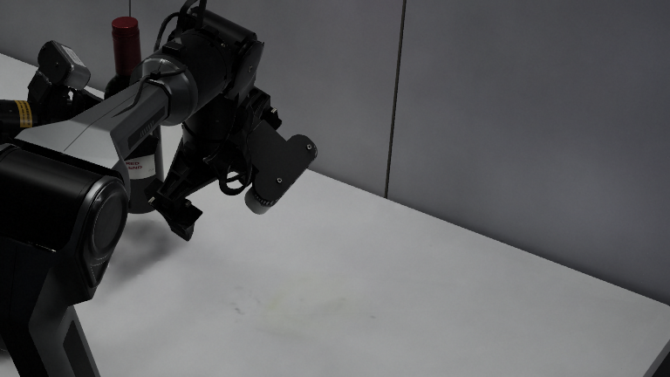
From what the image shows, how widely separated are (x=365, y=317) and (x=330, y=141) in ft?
0.995

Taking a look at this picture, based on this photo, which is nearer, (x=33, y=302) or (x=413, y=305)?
(x=33, y=302)

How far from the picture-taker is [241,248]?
179.8 centimetres

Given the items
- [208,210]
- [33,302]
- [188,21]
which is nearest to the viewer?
[33,302]

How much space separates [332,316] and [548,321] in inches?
9.57

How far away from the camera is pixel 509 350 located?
1.662 m

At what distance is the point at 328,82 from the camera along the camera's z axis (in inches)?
73.92

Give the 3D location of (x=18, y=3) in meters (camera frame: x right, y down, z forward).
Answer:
(-0.440, -0.258, 2.115)

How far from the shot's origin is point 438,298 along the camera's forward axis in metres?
1.735

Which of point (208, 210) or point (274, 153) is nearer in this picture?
point (274, 153)

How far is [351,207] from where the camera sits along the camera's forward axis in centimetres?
188.6

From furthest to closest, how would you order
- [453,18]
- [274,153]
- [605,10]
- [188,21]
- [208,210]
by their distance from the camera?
[208,210] > [453,18] > [605,10] > [274,153] > [188,21]

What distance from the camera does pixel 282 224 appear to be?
1845mm

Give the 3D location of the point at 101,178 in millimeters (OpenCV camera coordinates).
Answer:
(-160, -7, 1039)

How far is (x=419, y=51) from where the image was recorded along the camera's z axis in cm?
178.2

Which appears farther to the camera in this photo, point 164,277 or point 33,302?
point 164,277

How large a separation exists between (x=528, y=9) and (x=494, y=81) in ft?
0.347

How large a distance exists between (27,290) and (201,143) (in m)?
0.319

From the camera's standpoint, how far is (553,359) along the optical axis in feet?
5.421

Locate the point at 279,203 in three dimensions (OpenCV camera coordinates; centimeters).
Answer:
(-6.9, 1.9, 188.4)

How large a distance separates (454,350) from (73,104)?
19.51 inches

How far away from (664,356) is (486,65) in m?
0.385

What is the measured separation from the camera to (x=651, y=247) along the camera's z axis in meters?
1.740
